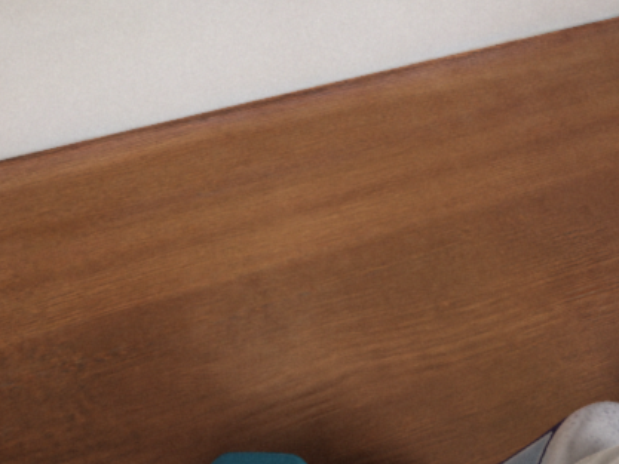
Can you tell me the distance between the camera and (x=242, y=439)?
1.167 feet

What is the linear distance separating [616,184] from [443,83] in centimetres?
15.2

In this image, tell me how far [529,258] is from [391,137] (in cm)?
13.5

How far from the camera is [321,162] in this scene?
47.4 centimetres

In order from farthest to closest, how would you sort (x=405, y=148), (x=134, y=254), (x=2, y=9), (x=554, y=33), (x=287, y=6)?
(x=554, y=33), (x=405, y=148), (x=287, y=6), (x=134, y=254), (x=2, y=9)

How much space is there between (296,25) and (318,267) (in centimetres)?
17.3

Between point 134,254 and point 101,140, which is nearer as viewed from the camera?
point 134,254

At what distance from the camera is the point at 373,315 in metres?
0.41

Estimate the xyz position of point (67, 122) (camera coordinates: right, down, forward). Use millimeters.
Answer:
(-171, -77, 446)

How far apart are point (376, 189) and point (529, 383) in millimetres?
167

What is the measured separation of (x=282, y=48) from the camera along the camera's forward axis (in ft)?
1.55

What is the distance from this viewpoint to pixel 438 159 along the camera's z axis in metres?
0.49

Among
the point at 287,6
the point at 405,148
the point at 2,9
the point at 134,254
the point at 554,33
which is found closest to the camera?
the point at 2,9

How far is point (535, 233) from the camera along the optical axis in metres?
0.46

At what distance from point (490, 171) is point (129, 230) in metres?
0.27

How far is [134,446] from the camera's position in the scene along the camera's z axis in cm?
34.7

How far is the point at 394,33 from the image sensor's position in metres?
0.51

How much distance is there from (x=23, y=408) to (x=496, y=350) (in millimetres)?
287

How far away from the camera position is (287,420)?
0.36m

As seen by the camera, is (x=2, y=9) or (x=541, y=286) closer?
(x=2, y=9)

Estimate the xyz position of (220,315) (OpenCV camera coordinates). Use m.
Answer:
(-0.056, 0.053, 0.398)

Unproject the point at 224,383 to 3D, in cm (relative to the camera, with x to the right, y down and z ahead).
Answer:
(-5.0, 9.0, 37.3)

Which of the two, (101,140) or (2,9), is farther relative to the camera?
(101,140)
